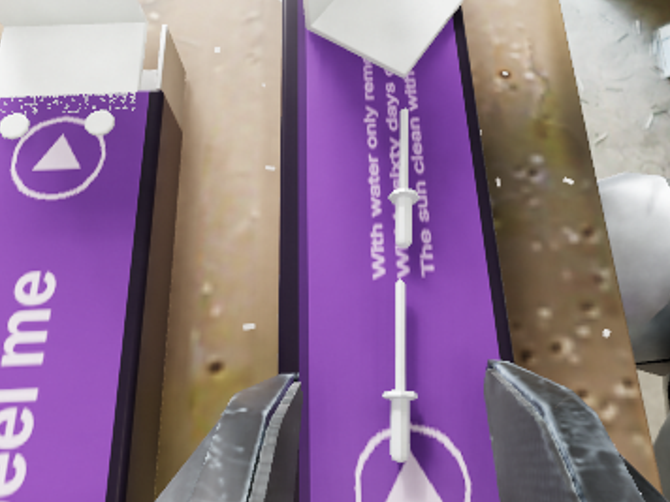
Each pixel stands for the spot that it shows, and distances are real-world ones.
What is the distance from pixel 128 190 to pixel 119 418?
0.189ft

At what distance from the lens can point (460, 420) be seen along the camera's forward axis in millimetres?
121

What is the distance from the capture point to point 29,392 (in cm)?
12.6

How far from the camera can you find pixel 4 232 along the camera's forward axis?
142mm

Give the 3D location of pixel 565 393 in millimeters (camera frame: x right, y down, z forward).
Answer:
(33, 21, 78)

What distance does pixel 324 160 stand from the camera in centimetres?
14.8

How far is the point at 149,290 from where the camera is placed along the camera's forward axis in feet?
0.458

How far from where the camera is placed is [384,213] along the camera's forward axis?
14.2 cm

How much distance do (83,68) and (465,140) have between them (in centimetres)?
11.0

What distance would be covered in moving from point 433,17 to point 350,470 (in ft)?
0.417

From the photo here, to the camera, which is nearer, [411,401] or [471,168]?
[411,401]

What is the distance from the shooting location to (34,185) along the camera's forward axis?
0.483ft

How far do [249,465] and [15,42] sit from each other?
0.157 meters

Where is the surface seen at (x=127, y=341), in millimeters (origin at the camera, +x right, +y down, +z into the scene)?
(-48, 21, 130)

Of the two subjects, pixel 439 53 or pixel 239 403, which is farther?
pixel 439 53

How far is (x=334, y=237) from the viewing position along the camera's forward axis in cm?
13.9

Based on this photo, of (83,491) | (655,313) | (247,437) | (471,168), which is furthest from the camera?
(655,313)
